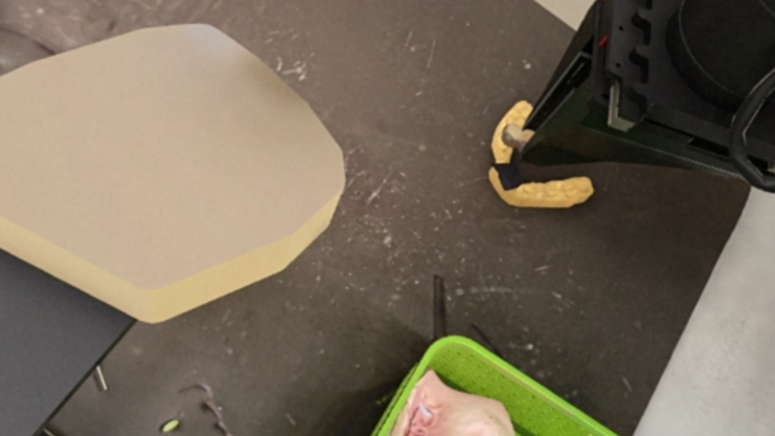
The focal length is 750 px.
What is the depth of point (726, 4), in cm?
28.1
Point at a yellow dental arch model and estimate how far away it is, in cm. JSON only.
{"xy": [568, 195], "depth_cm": 43.4}
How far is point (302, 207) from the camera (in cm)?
19.4
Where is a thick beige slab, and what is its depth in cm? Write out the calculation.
Pixel: (120, 172)
Edges: (66, 51), (179, 314)
Apparent size = √((179 - 66)² + (314 - 51)²) = 286 px
Actual size ≈ 7.3 cm
Distance from the camera = focal length × actual size / apparent size = 750 × 7.3 / 286 = 19.1 cm
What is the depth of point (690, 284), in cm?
44.9
